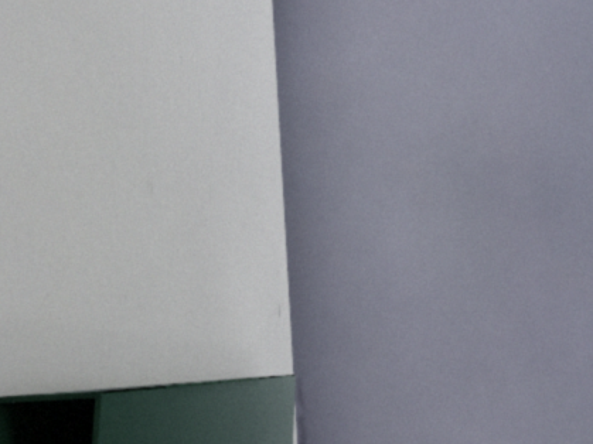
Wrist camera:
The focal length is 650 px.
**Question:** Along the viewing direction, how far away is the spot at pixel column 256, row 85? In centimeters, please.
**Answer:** 51.3

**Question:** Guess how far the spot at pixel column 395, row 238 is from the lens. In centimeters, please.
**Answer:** 66.0

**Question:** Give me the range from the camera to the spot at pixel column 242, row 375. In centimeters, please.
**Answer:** 36.1

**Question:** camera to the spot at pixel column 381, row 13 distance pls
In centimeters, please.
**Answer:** 70.9

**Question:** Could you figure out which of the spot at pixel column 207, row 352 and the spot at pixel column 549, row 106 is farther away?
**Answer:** spot at pixel column 549, row 106

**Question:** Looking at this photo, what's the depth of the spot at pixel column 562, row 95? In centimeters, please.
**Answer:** 67.4

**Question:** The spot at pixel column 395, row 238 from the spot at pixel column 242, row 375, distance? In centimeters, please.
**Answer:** 32.9

